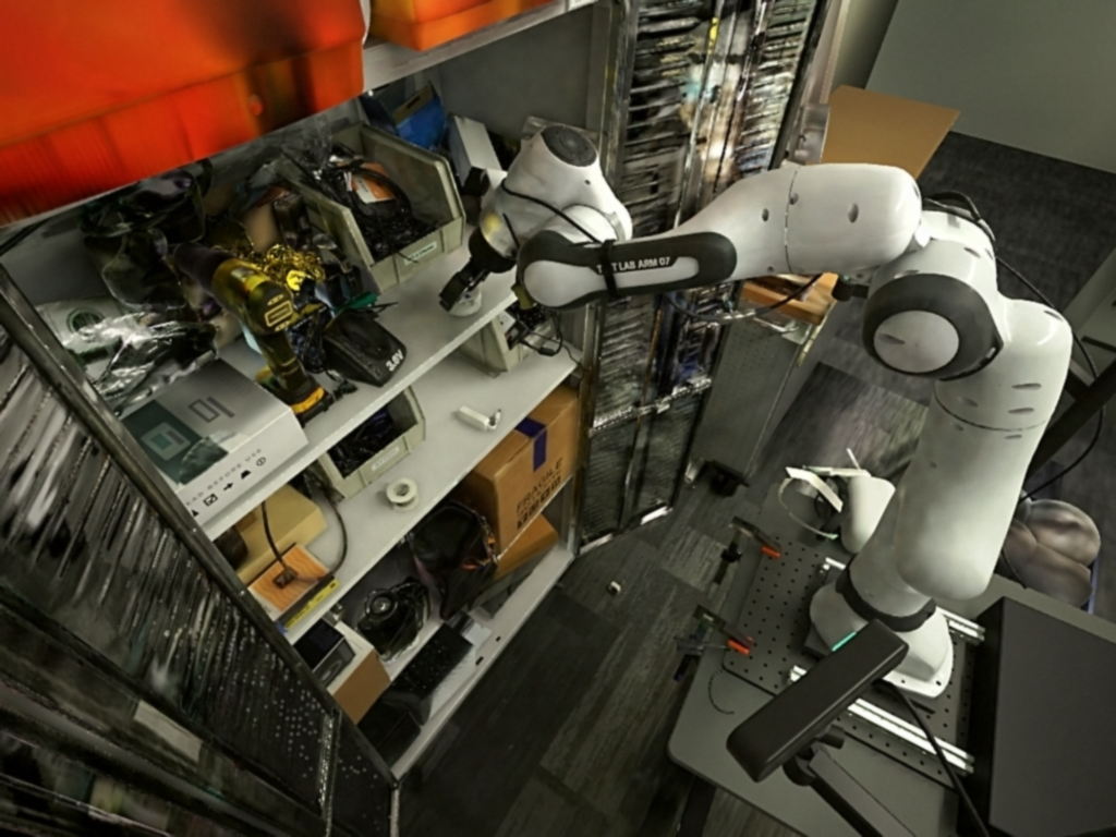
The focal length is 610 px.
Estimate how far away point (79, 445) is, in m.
0.489
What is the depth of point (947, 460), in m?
0.691
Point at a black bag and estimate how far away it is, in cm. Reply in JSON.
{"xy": [468, 547], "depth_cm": 130.8}
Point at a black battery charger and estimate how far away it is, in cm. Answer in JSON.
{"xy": [365, 350], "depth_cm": 88.2}
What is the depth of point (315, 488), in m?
1.140
